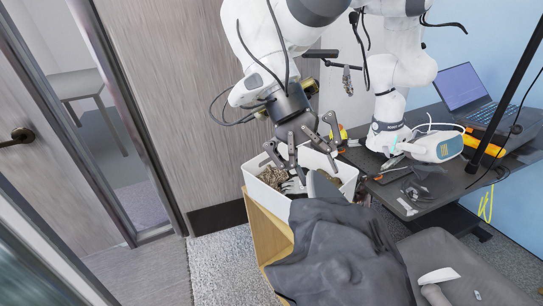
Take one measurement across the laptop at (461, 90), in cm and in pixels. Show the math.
Real span ≈ 23.7 cm
Edges: (448, 67), (472, 110)
Span in pixels = √((472 − 448)² + (110 − 67)²) = 49 px
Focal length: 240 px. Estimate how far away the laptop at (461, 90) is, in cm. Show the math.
Distance from the camera = focal length × real span / span in pixels = 240 × 23.7 / 49 = 116.1 cm
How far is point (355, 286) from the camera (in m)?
0.226
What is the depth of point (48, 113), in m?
1.108
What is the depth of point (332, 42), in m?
1.461
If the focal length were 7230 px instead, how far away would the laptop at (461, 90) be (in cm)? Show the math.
Distance from the camera = focal length × real span / span in pixels = 7230 × 23.7 / 49 = 3497.0 cm
